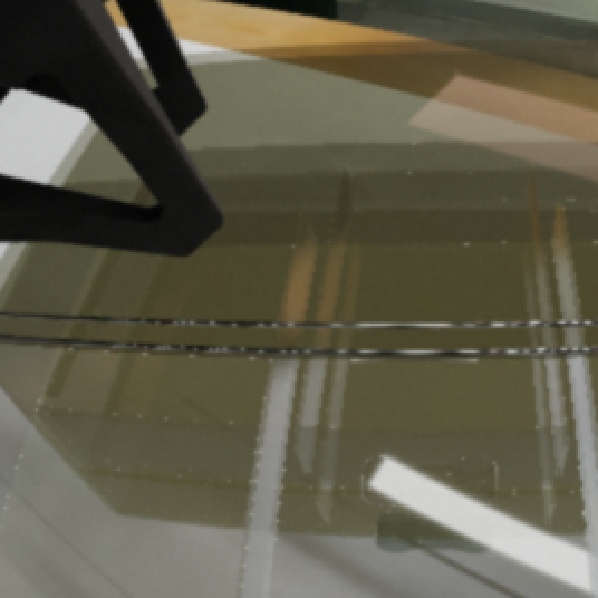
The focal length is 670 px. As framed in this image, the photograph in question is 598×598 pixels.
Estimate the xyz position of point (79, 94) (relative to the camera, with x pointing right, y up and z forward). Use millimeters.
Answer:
(-40, 34, 111)

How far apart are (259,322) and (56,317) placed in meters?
0.051

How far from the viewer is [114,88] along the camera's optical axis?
113mm

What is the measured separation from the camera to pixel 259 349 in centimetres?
13.8

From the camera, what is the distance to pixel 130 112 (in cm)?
12.0

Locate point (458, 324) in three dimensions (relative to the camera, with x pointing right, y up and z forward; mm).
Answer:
(32, -5, 132)

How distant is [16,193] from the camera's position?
0.433ft

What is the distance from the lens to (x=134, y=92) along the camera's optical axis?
11.7 cm

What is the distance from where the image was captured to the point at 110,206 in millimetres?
144

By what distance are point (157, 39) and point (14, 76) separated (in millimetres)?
80

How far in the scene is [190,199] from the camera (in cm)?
14.5

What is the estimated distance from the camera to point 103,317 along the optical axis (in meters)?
0.152

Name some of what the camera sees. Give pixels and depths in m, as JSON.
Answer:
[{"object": "clear storage box", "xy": [239, 460], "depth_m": 0.161}]
